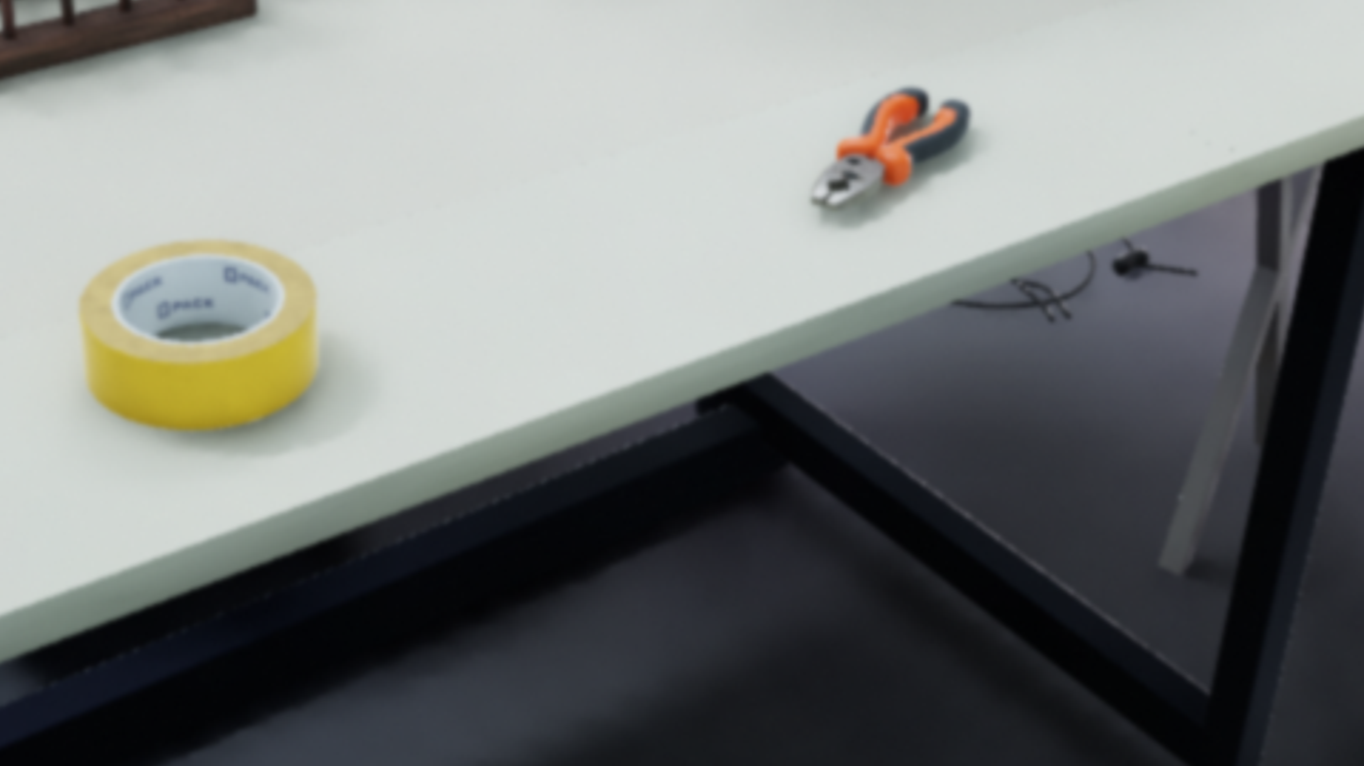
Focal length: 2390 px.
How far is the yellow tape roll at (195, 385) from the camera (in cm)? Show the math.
Real size ≈ 11.2 cm
Edges: (80, 334), (318, 334)
Size in the image = 318 − 80 = 238 px
Depth = focal length × real size ÷ size in the image = 2390 × 11.2 ÷ 238 = 112.5 cm
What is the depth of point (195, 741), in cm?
201.7
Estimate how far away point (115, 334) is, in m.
1.139
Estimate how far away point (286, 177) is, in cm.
135.7
